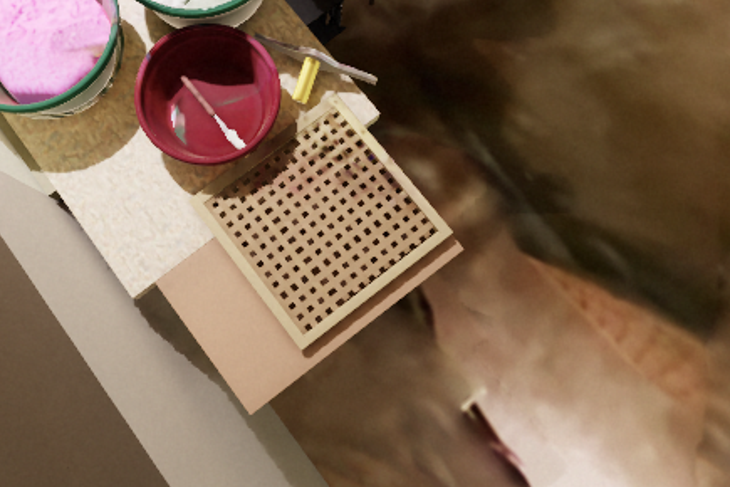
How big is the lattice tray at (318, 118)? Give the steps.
Physical size ≈ 39.8 cm
Edge pixels: (245, 275), (393, 161)
Size in the image = sqrt((393 - 245)^2 + (275 - 161)^2) = 187 px
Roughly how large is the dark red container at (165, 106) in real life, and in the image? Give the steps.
Physical size ≈ 30.6 cm
Edge pixels: (134, 94), (281, 94)
Size in the image = 281 - 134 = 147 px
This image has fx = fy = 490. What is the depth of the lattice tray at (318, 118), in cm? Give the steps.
Depth = focal length * physical size / size in the image = 490 * 39.8 / 187 = 104.3 cm
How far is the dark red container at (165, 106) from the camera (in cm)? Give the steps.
Depth = focal length * physical size / size in the image = 490 * 30.6 / 147 = 102.0 cm
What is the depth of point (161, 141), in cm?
102.7
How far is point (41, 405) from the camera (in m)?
0.535
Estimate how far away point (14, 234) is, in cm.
78.3
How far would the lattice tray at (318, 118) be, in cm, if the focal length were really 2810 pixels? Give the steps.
Depth = focal length * physical size / size in the image = 2810 * 39.8 / 187 = 598.1 cm
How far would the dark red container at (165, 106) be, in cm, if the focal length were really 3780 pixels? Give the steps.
Depth = focal length * physical size / size in the image = 3780 * 30.6 / 147 = 786.9 cm
